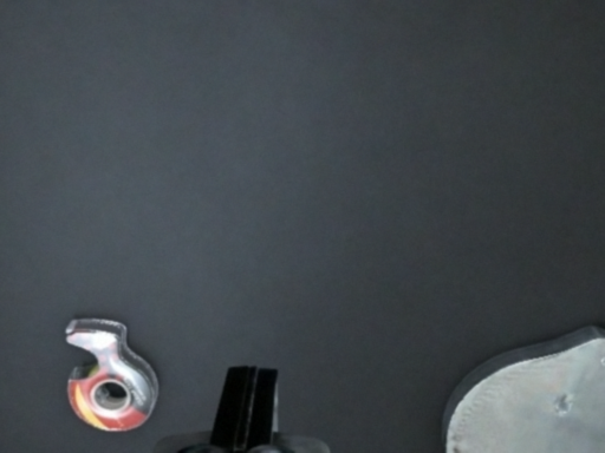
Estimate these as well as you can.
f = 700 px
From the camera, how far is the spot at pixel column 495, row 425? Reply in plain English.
529 millimeters or so.
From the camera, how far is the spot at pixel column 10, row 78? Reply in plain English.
452 millimeters or so.
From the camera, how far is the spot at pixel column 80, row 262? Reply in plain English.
500 millimeters or so.
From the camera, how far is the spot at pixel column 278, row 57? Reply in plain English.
447 millimeters or so.
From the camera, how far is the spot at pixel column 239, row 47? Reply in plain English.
445 millimeters or so.
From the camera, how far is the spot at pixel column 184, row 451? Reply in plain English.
125 millimeters or so.
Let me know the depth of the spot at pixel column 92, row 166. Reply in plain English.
The camera is 474 millimeters from the spot at pixel column 92, row 166.
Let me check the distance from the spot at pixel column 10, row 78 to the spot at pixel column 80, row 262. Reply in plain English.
135 millimeters or so.
